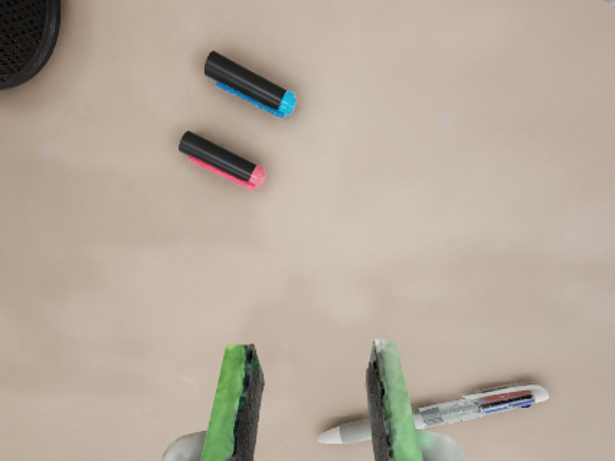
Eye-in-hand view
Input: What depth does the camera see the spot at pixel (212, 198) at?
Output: roughly 0.155 m
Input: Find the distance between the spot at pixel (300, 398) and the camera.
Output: roughly 0.193 m
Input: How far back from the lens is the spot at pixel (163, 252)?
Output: roughly 0.166 m
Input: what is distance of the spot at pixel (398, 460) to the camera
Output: roughly 0.072 m
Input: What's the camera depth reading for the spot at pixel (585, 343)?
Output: roughly 0.171 m
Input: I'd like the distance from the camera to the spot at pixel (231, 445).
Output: roughly 0.076 m
